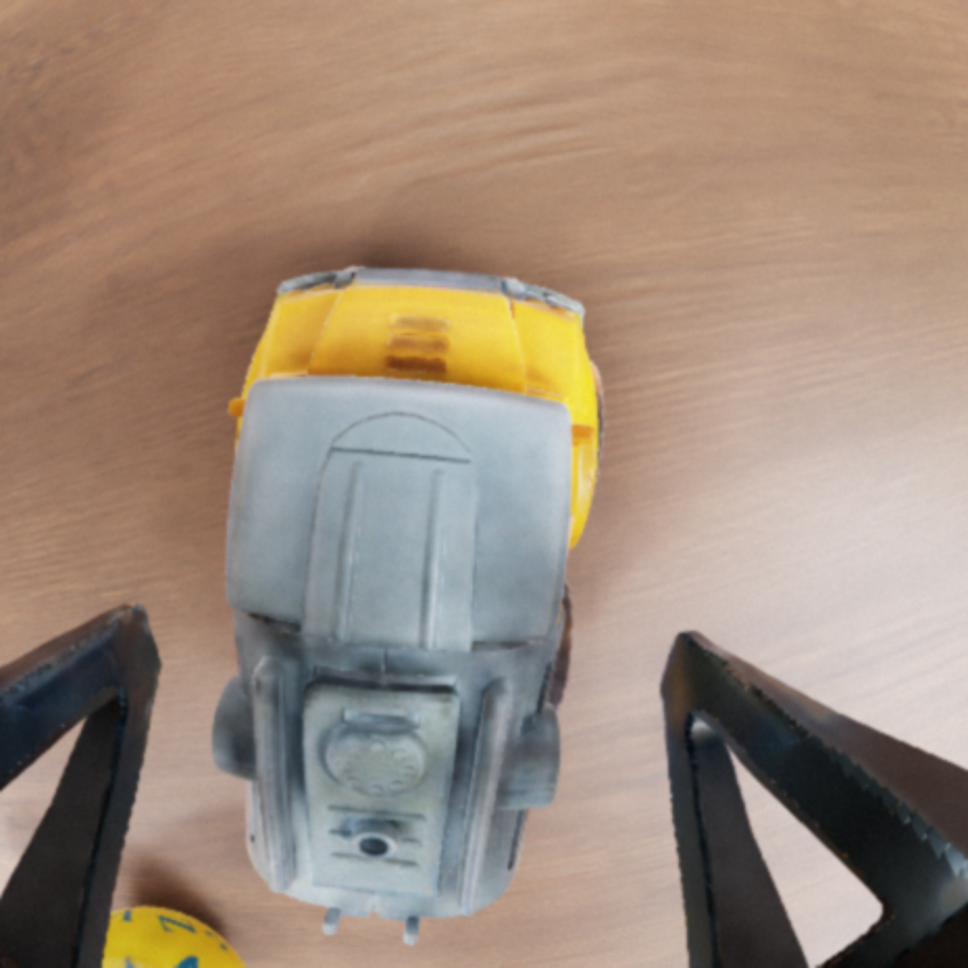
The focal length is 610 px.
Question: Q: in the end effector's frame, how should the end effector translate to align with the spot at pixel [80, 94]? Give it in centimeters. Number only. Count right and up as positive.
Answer: [-9.1, 10.3]

Question: Q: in the end effector's frame, how should the end effector translate to align with the spot at pixel [427, 30]? Give it in centimeters. Number only. Use signs: + is right and up.
Answer: [0.2, 10.9]

Question: Tell me how far into the scene the spot at pixel [80, 94] sits, measured from the camera. Give it in centimeters. Number only.
Answer: 12.7

Question: Range to the spot at pixel [427, 30]? Give it in centimeters. Number only.
Answer: 12.0

